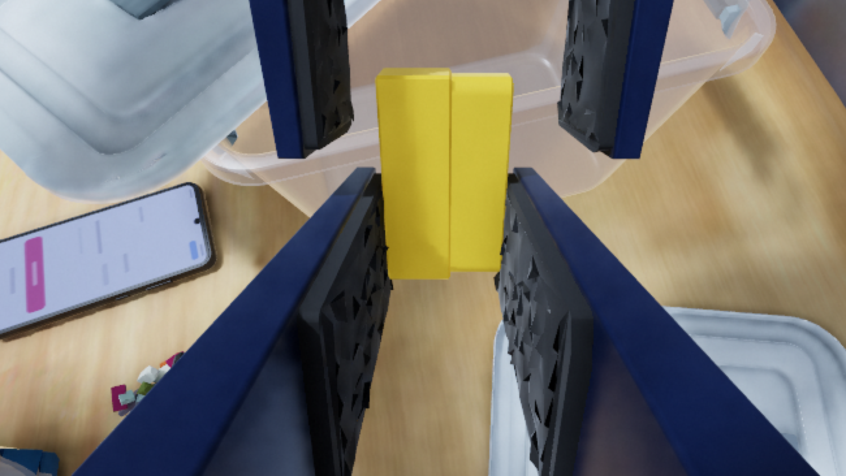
[request] From fingertips to the phone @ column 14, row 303, what's the distance? Report lengths in metres. Number only.
[reply] 0.40
